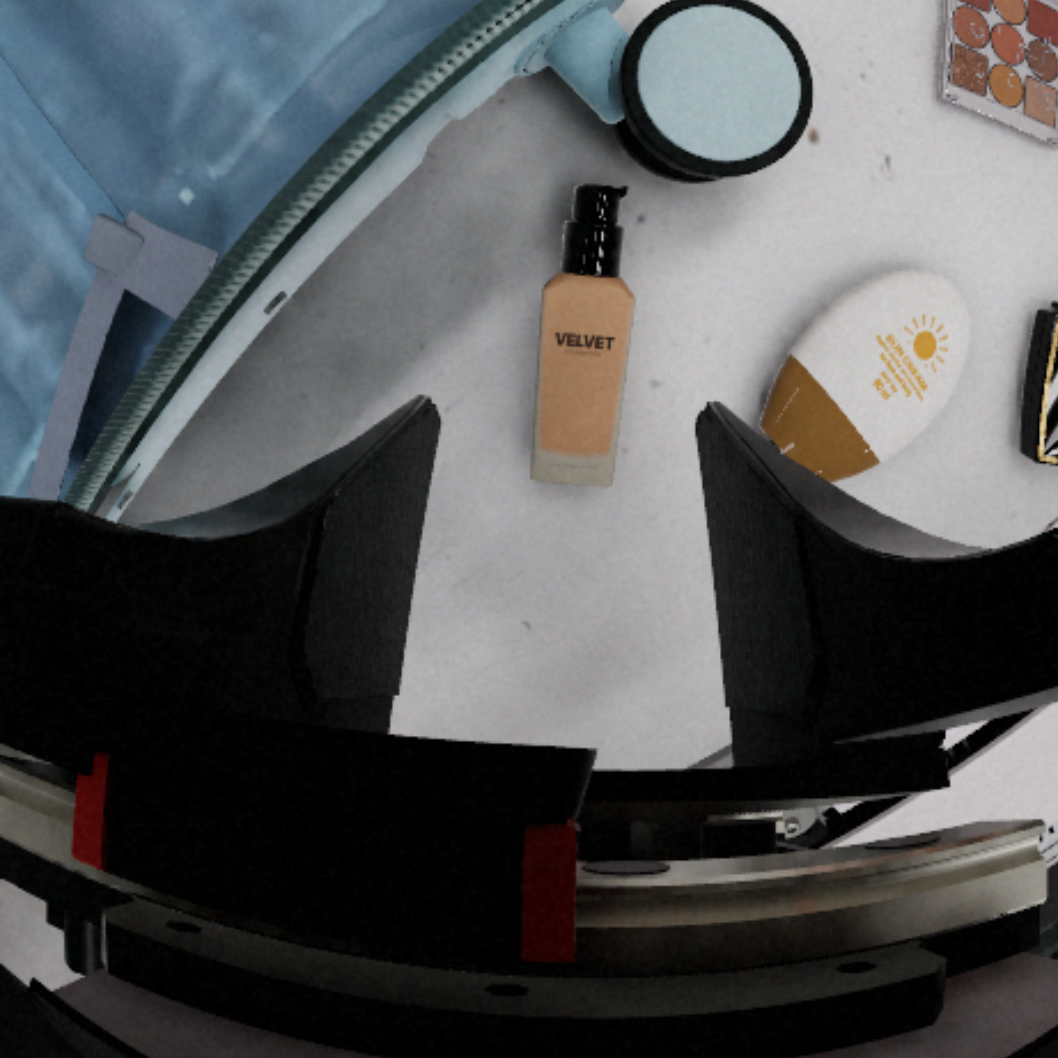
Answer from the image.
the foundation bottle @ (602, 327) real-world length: 0.084 m
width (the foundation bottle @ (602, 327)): 0.028 m
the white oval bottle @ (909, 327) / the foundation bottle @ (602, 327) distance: 0.107 m
